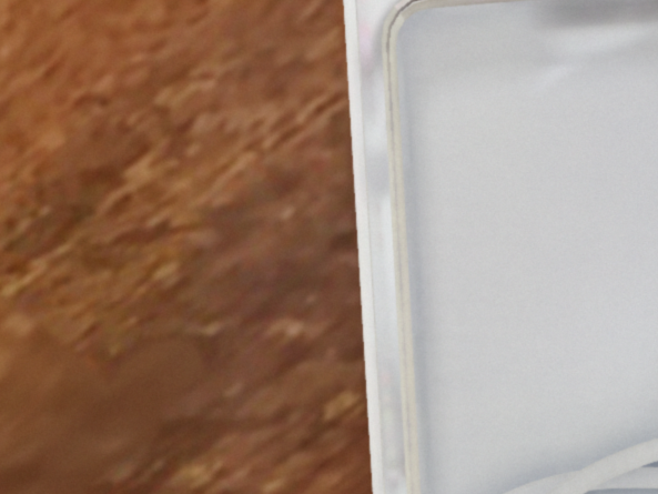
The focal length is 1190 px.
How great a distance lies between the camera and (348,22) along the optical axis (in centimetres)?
16.6

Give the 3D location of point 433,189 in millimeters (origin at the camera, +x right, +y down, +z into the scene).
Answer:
(19, -10, 211)

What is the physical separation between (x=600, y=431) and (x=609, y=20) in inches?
2.90

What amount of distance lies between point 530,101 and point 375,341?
5.9 cm

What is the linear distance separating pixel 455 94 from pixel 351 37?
0.150 feet

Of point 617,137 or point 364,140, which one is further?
point 617,137

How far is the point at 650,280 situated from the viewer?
0.212 meters

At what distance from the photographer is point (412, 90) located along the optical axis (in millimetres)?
208

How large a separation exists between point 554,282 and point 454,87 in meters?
0.039

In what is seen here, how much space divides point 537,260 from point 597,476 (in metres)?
0.040

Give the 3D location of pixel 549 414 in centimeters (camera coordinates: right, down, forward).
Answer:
(4.0, 3.0, 21.7)

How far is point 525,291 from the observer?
0.213 metres

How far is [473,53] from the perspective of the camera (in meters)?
0.207

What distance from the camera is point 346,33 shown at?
6.56 inches

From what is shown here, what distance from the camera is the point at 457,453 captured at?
218 mm

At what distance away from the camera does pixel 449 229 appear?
21.2 cm

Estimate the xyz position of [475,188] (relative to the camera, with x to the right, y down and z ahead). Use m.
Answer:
(0.026, -0.010, 0.210)

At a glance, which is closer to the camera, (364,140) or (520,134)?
(364,140)

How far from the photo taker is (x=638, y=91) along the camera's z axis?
20.6 centimetres
